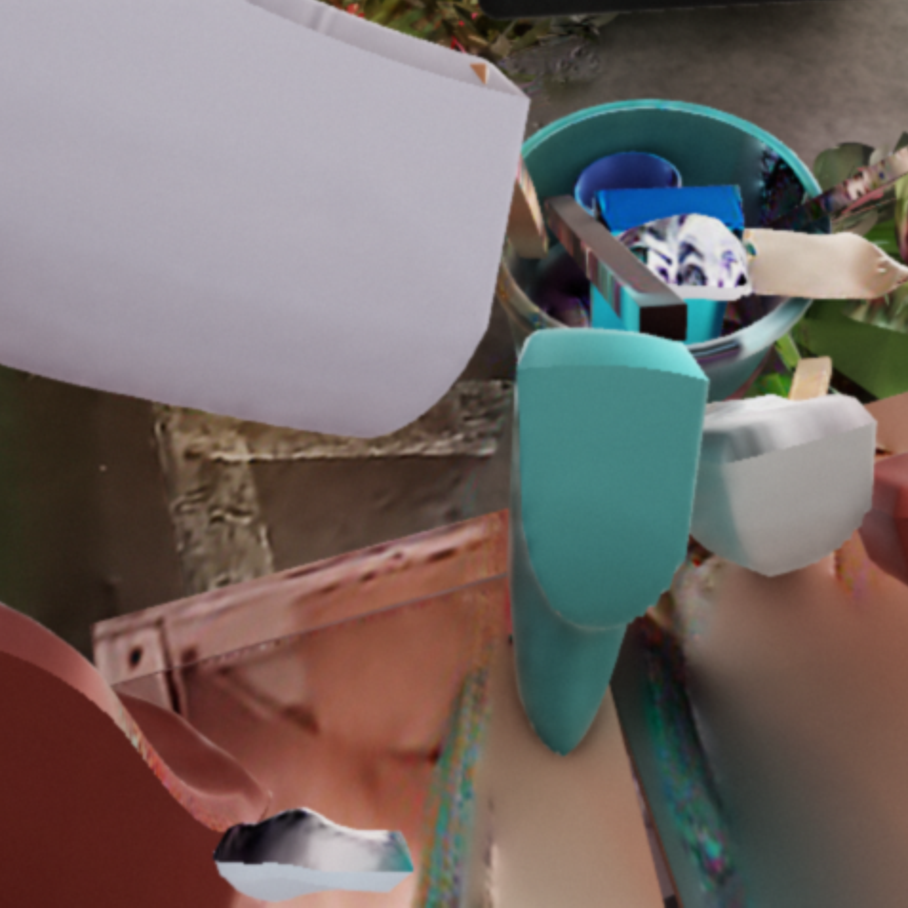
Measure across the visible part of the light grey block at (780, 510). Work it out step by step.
True size ~ 10.8 cm
Edge pixels: (777, 574), (787, 400)
Apparent size = sqrt((787 - 777)**2 + (574 - 400)**2) = 174 px
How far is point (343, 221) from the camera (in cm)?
34.5
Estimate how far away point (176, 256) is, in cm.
31.9
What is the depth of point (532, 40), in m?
1.124
